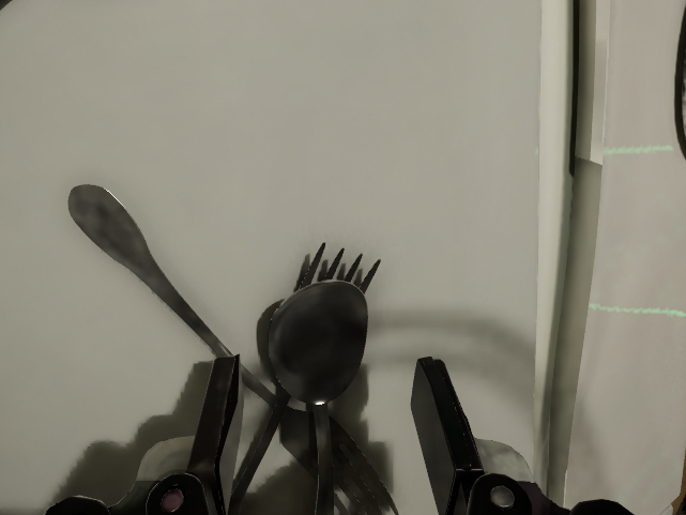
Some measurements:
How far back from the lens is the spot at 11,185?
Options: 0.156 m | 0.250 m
0.156 m
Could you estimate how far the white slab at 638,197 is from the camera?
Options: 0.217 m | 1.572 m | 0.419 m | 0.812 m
0.217 m
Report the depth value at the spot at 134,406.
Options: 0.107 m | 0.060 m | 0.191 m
0.191 m
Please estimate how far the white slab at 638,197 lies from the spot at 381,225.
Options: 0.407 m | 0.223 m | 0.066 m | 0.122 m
0.122 m
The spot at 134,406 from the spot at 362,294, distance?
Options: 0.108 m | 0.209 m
0.108 m
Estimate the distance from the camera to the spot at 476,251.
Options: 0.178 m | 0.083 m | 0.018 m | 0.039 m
0.178 m
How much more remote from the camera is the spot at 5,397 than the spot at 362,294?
0.026 m
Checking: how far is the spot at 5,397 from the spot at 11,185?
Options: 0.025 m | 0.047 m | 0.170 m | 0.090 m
0.090 m
